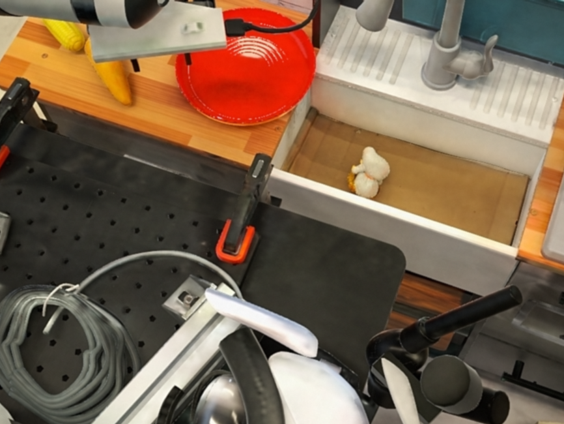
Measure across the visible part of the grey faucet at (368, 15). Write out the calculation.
Real span ~ 3.9 cm
Endpoints: (355, 15), (388, 15)
Span in pixels = 388 - 355 = 33 px
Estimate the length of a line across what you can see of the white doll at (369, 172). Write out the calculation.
Real span ~ 5.8 cm
Endpoints: (356, 193), (381, 157)
Span in pixels = sqrt((381 - 356)**2 + (193 - 157)**2) = 44 px
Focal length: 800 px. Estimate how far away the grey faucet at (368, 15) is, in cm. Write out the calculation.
Distance from the camera = focal length * real span / span in pixels = 800 * 3.9 / 33 = 94.5 cm
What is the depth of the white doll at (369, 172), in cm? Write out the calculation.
Distance from the camera = focal length * real span / span in pixels = 800 * 5.8 / 44 = 105.5 cm
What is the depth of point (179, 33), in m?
0.793
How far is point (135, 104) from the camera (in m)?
1.045
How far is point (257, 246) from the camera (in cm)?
77.3
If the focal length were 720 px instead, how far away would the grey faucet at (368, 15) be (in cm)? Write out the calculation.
Distance from the camera = focal length * real span / span in pixels = 720 * 3.9 / 33 = 85.1 cm
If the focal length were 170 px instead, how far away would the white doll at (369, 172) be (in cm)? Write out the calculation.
Distance from the camera = focal length * real span / span in pixels = 170 * 5.8 / 44 = 22.4 cm
